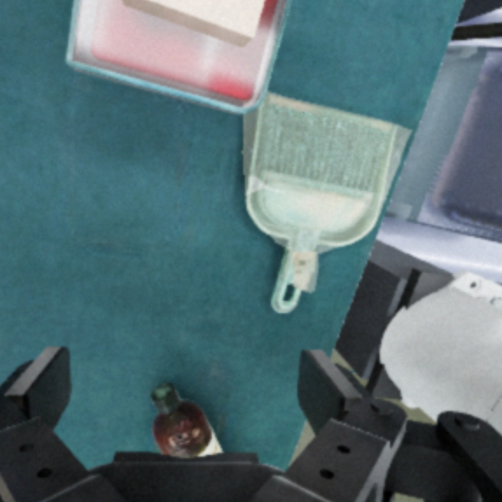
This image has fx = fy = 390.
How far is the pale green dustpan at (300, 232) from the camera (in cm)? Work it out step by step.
Actual size ≈ 20.8 cm
Edges: (280, 313), (331, 108)
Size in the image = √((331 - 280)² + (313 - 108)²) = 211 px
Depth = focal length · actual size / size in the image = 390 · 20.8 / 211 = 38.4 cm
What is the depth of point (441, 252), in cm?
85.6
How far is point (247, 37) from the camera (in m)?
0.152
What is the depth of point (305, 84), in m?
0.371
